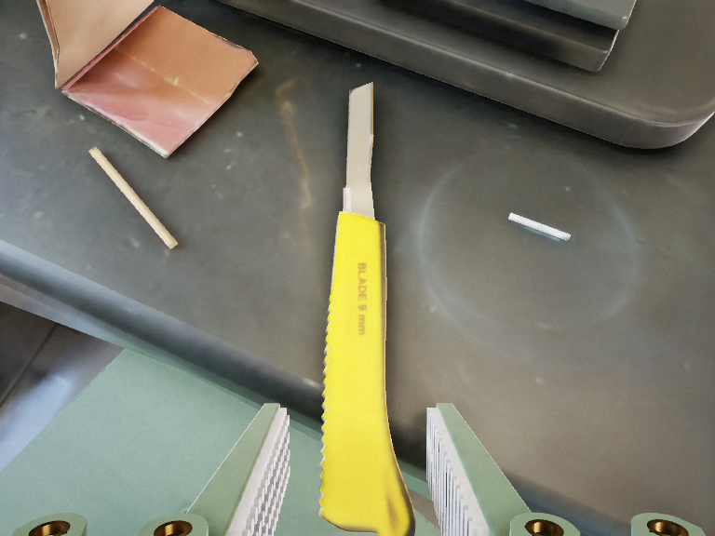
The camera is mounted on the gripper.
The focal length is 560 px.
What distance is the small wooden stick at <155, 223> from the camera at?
About 0.217 metres.
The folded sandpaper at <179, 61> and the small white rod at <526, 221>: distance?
About 0.164 metres.
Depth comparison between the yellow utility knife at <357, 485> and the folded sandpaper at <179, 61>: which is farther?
The folded sandpaper.
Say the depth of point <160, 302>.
About 0.207 metres.
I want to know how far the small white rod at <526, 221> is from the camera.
About 0.218 metres.
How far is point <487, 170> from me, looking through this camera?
About 0.231 metres.
